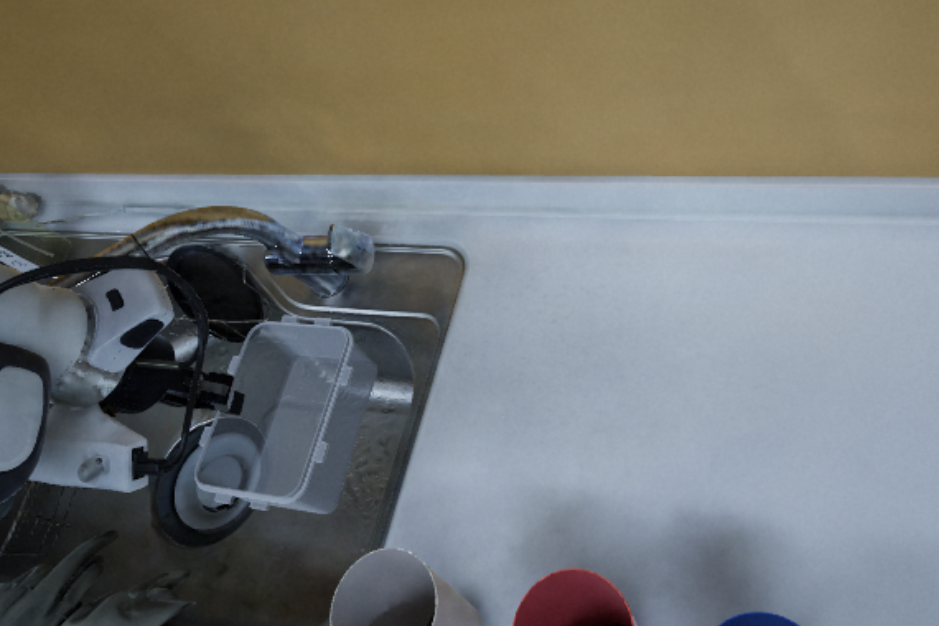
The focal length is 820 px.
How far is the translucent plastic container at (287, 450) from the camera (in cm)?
79.5
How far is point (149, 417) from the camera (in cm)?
126.3
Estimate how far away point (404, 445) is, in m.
0.900
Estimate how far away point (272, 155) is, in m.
1.030
